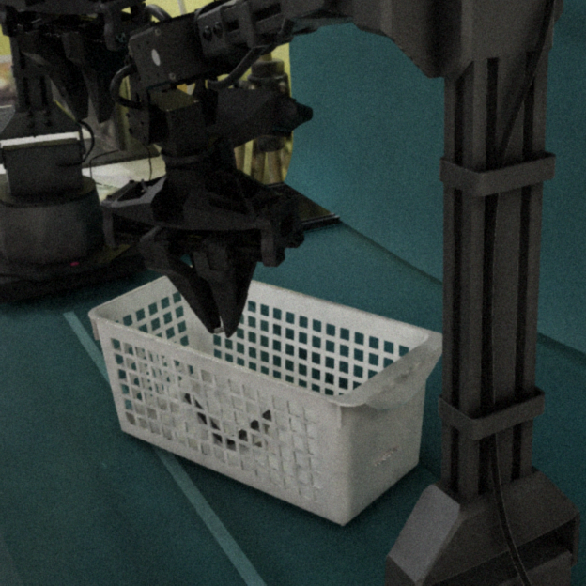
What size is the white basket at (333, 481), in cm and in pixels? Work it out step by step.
Physical size: about 29.2 cm
Edges: (101, 345), (420, 437)
Apparent size = sqrt((420 - 101)^2 + (437 - 345)^2) = 332 px
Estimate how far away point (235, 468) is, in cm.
89.4
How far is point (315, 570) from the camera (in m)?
0.792
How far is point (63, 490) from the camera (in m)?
0.900
